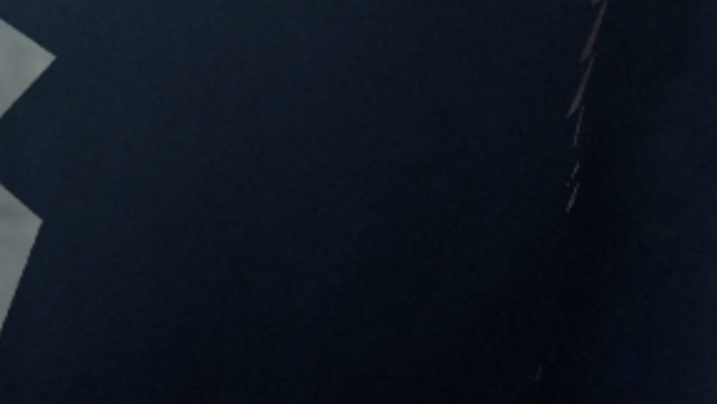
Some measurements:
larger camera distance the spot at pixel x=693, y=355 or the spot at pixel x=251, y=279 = The spot at pixel x=693, y=355
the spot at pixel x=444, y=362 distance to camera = 11 centimetres
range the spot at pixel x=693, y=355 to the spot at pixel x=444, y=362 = 6 centimetres
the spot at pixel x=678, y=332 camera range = 17 centimetres
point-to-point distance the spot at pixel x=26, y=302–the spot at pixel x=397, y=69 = 3 centimetres
